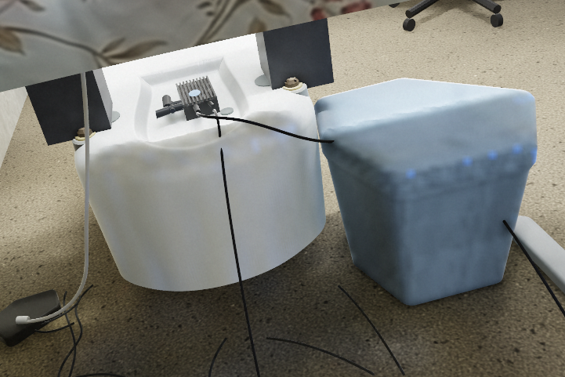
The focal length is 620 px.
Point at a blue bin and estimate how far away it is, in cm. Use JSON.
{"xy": [439, 239], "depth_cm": 125.4}
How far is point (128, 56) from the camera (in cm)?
47.9
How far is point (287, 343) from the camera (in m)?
1.328
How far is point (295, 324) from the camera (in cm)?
137.3
